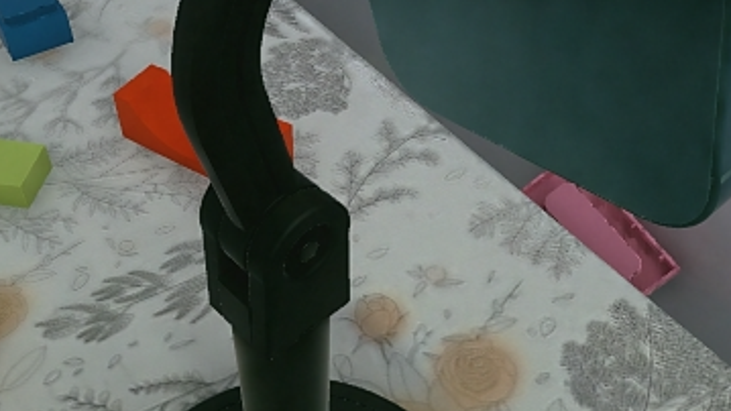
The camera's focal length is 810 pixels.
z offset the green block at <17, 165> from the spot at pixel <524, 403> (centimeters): 4.9
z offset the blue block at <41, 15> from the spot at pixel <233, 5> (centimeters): 29.7
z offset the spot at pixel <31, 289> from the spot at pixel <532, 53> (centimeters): 16.8
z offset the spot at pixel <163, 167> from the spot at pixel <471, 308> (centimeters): 4.4
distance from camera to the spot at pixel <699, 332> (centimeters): 33.4
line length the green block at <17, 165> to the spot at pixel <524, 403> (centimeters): 21.6
